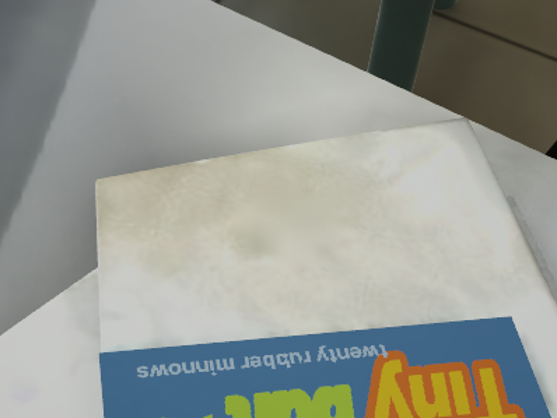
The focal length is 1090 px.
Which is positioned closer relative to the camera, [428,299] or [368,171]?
[428,299]

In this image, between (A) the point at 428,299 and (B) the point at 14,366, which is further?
(A) the point at 428,299

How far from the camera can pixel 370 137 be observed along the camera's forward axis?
29.6cm

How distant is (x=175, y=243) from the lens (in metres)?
0.263

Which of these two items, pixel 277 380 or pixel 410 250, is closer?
pixel 277 380

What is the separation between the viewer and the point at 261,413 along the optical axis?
0.234 m

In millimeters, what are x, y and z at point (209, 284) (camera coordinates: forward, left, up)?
(256, 16, -18)

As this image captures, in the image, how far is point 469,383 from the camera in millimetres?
245

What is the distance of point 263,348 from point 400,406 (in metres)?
0.033

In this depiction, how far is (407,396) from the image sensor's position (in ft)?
0.791

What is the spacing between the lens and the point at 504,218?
0.282 meters

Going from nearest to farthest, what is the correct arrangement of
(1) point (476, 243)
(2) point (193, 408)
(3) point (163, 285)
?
(2) point (193, 408)
(3) point (163, 285)
(1) point (476, 243)

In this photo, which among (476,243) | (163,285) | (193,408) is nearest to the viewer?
(193,408)

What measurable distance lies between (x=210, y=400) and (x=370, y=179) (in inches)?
3.17

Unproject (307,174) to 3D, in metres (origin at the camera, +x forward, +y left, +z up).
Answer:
(0.284, -0.007, 0.009)

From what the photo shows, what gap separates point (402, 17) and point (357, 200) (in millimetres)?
561

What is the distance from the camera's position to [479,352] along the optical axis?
0.826 feet

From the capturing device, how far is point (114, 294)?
0.251m

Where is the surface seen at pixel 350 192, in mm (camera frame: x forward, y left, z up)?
(282, -19, 4)

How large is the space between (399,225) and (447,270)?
1.7 centimetres

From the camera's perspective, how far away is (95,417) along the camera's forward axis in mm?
233

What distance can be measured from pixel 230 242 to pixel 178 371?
40 millimetres

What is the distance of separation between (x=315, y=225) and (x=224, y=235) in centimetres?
2.3
